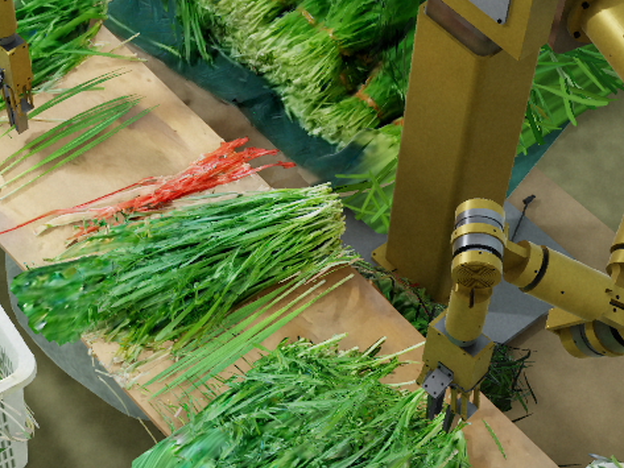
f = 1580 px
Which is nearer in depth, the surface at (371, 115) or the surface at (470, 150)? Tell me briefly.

Looks like the surface at (470, 150).

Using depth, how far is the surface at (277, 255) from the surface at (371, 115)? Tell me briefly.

It comes to 2.7 ft.

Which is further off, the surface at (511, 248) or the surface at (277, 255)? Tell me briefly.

The farther one is the surface at (277, 255).

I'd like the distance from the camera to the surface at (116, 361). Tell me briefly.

Close to 8.5 ft.

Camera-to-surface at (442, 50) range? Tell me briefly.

Somewhere near 8.8 ft.

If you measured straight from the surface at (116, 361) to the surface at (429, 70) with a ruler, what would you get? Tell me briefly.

I get 2.4 ft.

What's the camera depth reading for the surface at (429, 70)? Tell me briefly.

Its depth is about 9.0 ft.

